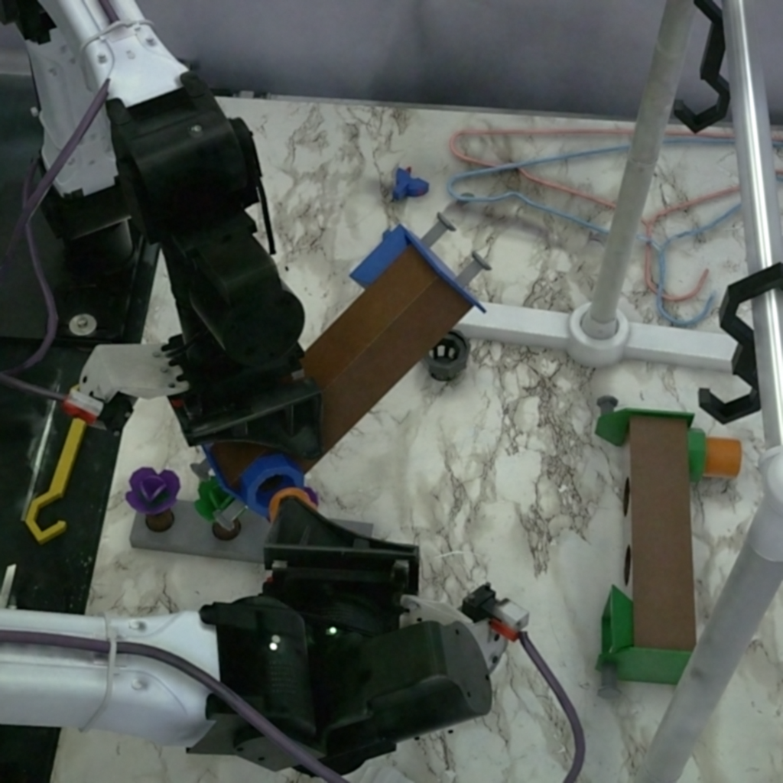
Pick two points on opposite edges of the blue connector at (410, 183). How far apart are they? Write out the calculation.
Actual span ≈ 3.4 cm
Opposite edges: (395, 184), (428, 182)
Span in pixels = √((428 − 395)² + (184 − 182)²) = 33 px
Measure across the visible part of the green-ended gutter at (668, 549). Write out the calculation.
Actual span ≈ 24.0 cm
Opposite edges: (668, 410), (668, 684)
Span in pixels = 684 − 410 = 274 px
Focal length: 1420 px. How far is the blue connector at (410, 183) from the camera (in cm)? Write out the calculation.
Depth = focal length × actual span / span in pixels = 1420 × 3.4 / 33 = 146.3 cm
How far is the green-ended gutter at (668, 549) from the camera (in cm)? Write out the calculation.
Depth = focal length × actual span / span in pixels = 1420 × 24.0 / 274 = 124.4 cm
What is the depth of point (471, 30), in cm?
149.5
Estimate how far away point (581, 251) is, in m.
1.416
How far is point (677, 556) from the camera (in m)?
1.164
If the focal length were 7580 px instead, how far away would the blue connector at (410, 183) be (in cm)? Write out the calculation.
Depth = focal length × actual span / span in pixels = 7580 × 3.4 / 33 = 781.0 cm
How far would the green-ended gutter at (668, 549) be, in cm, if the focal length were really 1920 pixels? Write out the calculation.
Depth = focal length × actual span / span in pixels = 1920 × 24.0 / 274 = 168.2 cm
